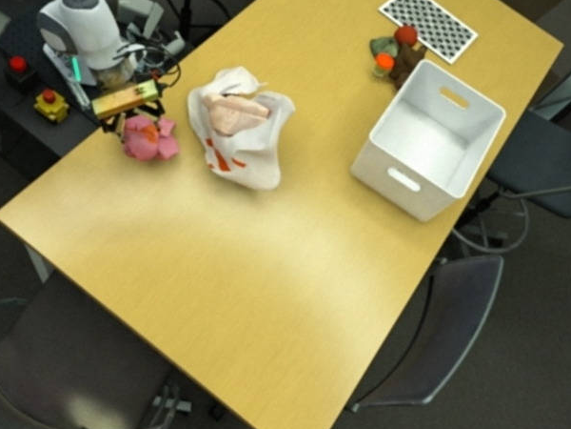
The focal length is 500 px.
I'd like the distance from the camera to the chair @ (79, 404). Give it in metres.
1.19

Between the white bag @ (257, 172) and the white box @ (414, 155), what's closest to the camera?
white bag

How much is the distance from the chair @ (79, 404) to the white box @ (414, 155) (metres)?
1.17

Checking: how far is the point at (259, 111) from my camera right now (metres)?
1.37

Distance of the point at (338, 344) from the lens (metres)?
1.21

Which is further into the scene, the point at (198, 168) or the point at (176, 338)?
point at (198, 168)

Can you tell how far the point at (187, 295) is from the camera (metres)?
1.17

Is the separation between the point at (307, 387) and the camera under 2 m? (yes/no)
Yes.

